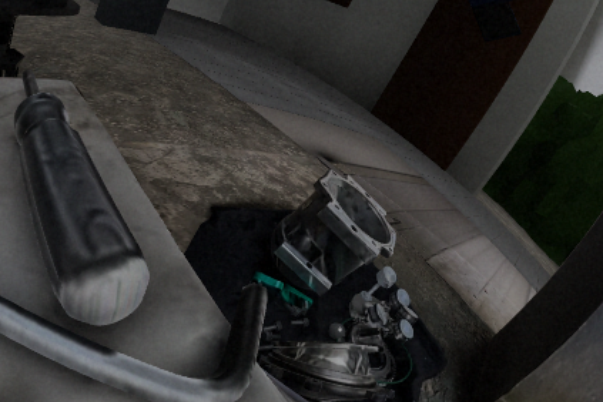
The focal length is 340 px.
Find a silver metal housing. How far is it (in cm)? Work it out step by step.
Pixel: (328, 254)
Edges: (298, 206), (357, 266)
Size in the image = √((357 - 298)² + (266 - 206)²) = 84 px
True size ≈ 12.3 cm
Distance from the camera = focal length · true size / size in the image = 340 · 12.3 / 84 = 49.8 cm
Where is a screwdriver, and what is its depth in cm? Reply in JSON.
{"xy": [90, 251], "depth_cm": 6.9}
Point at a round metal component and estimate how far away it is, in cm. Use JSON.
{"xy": [385, 369], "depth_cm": 45.5}
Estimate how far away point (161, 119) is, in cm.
80.1
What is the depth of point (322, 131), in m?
1.397
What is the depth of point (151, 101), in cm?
86.4
